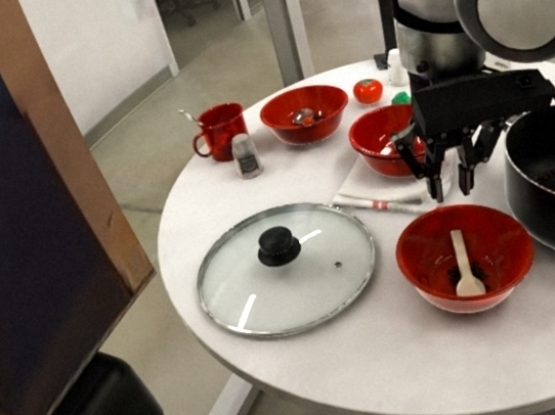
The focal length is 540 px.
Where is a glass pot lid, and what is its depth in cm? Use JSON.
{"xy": [289, 251], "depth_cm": 69.6}
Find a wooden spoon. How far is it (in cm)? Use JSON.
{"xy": [474, 284], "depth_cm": 61.9}
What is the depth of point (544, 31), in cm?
33.8
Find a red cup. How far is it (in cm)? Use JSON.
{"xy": [218, 145], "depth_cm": 92.1}
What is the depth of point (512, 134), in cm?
70.7
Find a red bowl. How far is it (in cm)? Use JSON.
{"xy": [487, 246], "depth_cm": 67.3}
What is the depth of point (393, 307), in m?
0.652
